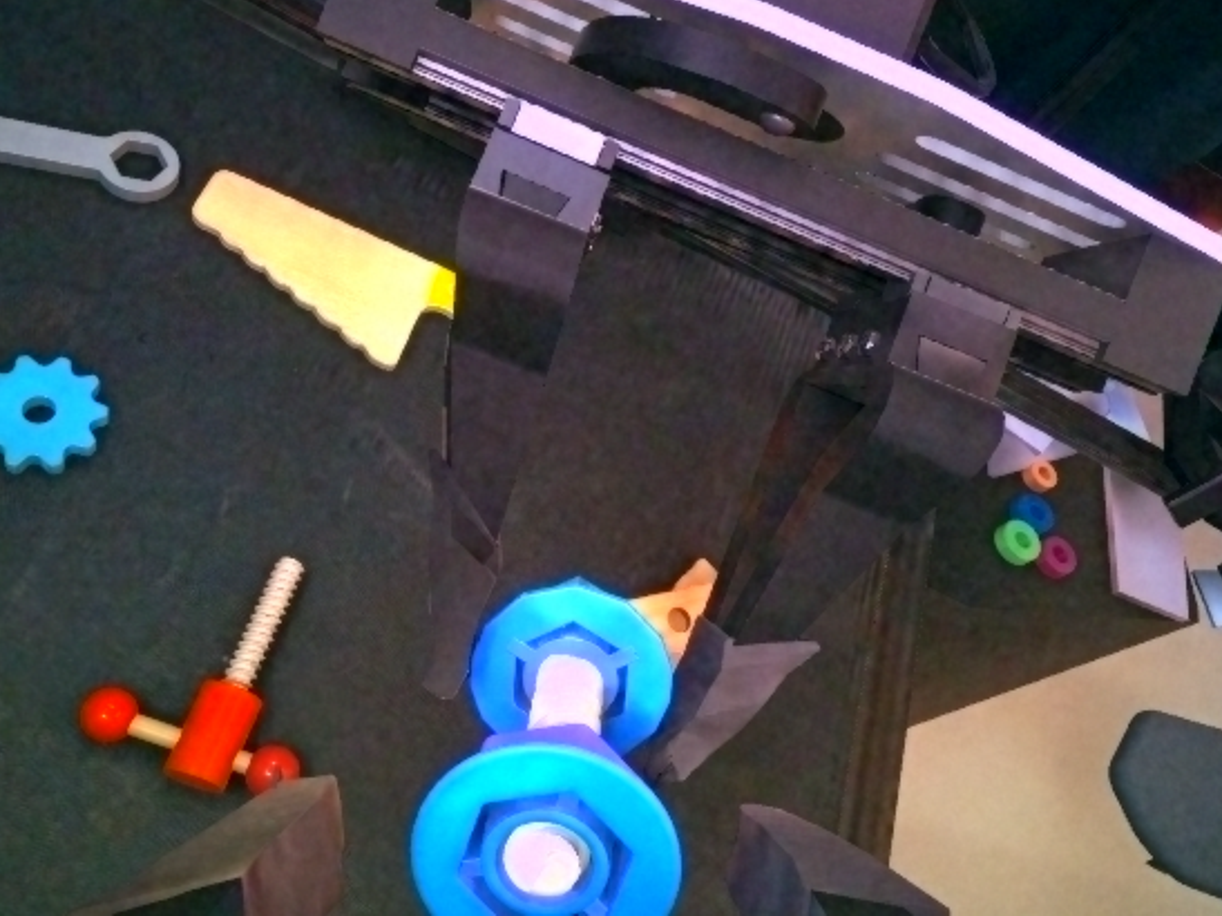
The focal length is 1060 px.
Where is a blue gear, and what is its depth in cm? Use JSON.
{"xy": [25, 447], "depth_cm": 44.2}
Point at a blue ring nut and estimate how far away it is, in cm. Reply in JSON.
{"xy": [548, 765], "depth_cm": 13.1}
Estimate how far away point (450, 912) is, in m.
0.138
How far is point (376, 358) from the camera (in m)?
0.527
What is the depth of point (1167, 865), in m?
0.776
